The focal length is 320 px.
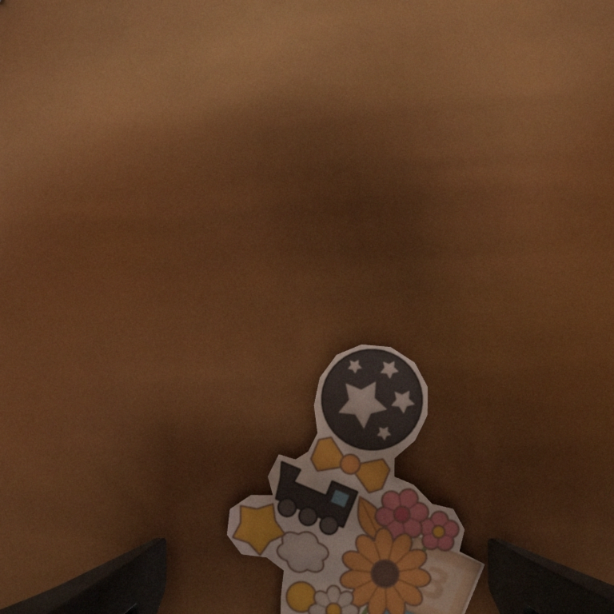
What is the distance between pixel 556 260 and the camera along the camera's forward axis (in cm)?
9.4

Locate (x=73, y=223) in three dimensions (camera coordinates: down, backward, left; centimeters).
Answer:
(-2.5, -9.6, 7.0)

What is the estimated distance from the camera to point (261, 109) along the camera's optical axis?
0.096 metres

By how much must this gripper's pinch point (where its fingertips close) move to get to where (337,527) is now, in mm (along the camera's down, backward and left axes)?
(-7, -3, -3)

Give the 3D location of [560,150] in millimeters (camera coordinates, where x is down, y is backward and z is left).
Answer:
(-46, -94, -74)

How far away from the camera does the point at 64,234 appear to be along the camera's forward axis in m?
0.096

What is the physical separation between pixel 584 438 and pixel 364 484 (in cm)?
6.5

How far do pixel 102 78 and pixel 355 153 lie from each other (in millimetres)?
79

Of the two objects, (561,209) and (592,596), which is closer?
(592,596)

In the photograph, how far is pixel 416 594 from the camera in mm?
92

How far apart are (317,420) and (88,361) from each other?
0.070 m

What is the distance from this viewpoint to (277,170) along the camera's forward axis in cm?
9.5

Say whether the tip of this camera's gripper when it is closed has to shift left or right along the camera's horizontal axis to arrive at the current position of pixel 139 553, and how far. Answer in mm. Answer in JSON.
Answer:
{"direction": "left", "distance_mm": 45}

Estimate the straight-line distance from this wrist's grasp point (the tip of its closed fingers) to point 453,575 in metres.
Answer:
0.037

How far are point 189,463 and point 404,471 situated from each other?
63 mm

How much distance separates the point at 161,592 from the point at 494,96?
0.549 ft

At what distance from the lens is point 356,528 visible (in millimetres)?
92

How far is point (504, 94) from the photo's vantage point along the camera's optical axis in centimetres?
9.5

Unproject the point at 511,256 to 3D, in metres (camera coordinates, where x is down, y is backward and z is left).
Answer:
(-0.015, -0.094, -0.060)

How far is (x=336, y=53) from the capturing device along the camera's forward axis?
0.313ft

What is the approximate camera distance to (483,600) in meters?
0.093

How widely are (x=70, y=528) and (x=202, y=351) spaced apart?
0.065 meters

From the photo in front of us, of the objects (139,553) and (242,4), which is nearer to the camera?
(139,553)

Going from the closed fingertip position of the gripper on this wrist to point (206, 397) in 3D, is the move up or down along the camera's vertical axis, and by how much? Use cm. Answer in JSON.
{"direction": "up", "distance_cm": 4.4}

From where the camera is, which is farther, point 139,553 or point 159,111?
point 159,111
